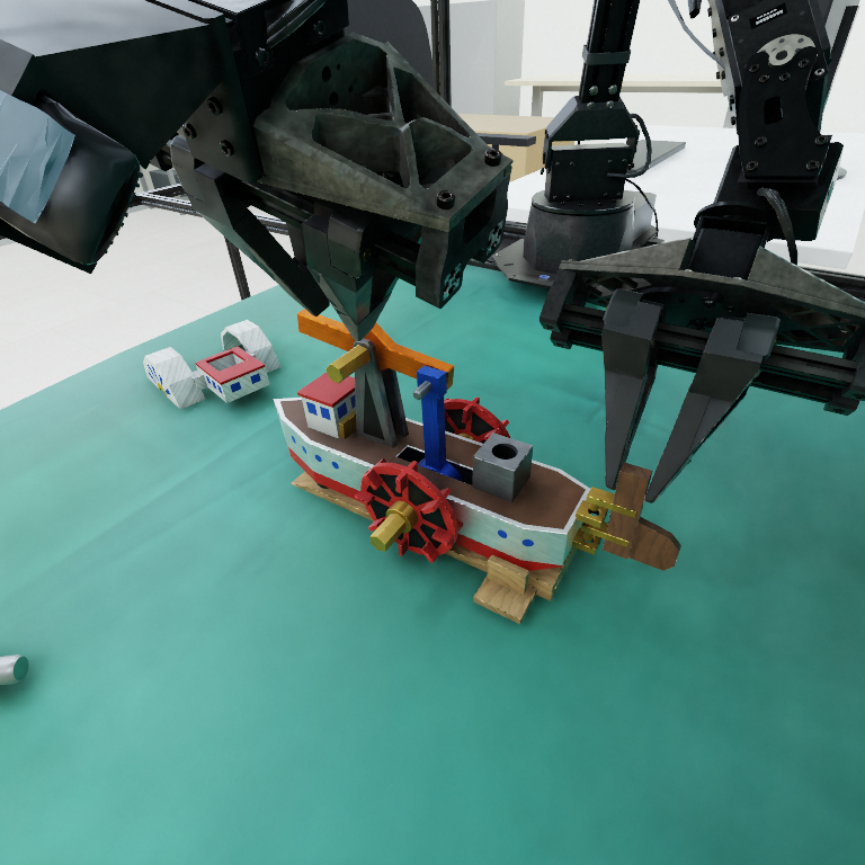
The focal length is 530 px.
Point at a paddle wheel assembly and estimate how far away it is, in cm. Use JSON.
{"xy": [408, 518], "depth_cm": 30.6}
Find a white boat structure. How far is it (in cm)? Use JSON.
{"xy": [222, 372], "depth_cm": 48.2}
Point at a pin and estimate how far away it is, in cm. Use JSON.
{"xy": [358, 358], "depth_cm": 30.5}
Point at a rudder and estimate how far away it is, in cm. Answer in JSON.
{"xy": [621, 531], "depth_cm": 28.1}
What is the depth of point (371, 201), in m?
0.16
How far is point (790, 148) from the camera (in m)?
0.24
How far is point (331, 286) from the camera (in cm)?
20.7
